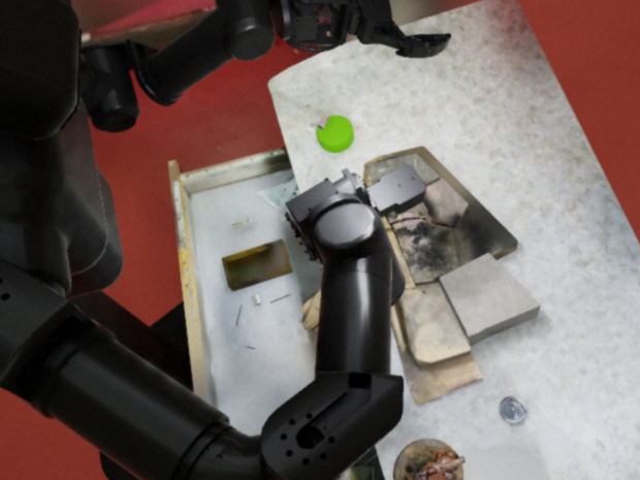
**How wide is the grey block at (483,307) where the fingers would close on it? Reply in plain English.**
The width of the grey block at (483,307) is 103 mm.

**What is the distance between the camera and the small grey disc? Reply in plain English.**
Looking through the camera, the small grey disc is about 1034 mm away.

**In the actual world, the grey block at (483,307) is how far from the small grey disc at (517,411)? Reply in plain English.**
The grey block at (483,307) and the small grey disc at (517,411) sit about 155 mm from each other.

